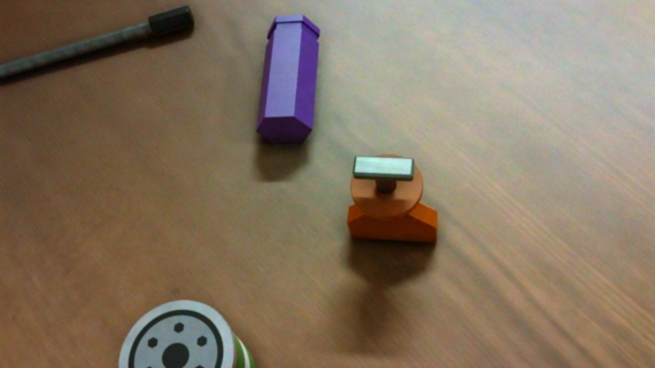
What's the distance from my viewpoint to the long thin rod located at (176, 20) in centimeters? Digits only.
42.1
Depth to the purple hexagonal prism located at (286, 54), please. Measure in centimeters. Digits only.
37.6
What's farther from the viewpoint: the spot at (199, 11) or the knob located at (395, 184)?
spot at (199, 11)
Please tell me whether the spot at (404, 191) or the spot at (9, 17) is farther from the camera.
spot at (9, 17)
Give me the depth of the spot at (453, 350). Measure in centimeters. Digits only.
31.7
Tell me the distance from the camera to the spot at (236, 220). Measure in centimeters. Digits only.
36.4
Which is the more distant of the spot at (419, 1) and the spot at (594, 179)?
spot at (419, 1)
